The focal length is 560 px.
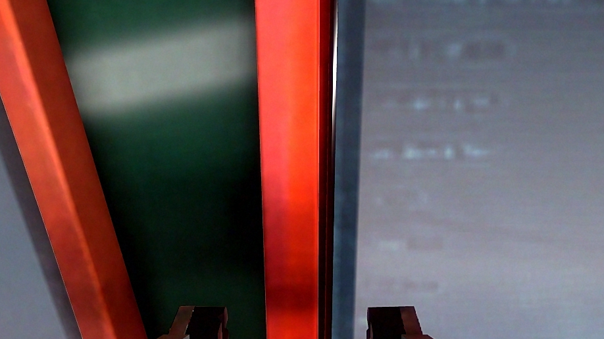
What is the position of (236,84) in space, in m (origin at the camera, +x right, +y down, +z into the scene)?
(-0.023, -0.031, 0.201)

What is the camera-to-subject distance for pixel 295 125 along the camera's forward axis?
7.06 inches

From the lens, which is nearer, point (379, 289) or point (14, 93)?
point (14, 93)

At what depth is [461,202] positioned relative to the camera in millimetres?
196

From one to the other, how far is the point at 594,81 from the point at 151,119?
6.02 inches

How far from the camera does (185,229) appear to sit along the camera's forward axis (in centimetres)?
22.0

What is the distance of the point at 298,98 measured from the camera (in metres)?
0.176

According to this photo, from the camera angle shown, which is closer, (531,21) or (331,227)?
(531,21)

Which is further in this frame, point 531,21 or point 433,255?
point 433,255

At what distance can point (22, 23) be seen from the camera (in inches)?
6.85

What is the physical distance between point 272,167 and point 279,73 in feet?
0.102

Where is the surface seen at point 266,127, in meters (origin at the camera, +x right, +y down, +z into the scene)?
(-0.011, -0.013, 0.180)

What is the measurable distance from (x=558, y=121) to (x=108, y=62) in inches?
6.15

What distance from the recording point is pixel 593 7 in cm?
17.3

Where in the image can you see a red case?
(42,102)

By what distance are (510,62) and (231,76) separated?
95 mm

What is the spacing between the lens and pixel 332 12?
0.576 feet

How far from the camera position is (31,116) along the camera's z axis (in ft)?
0.591
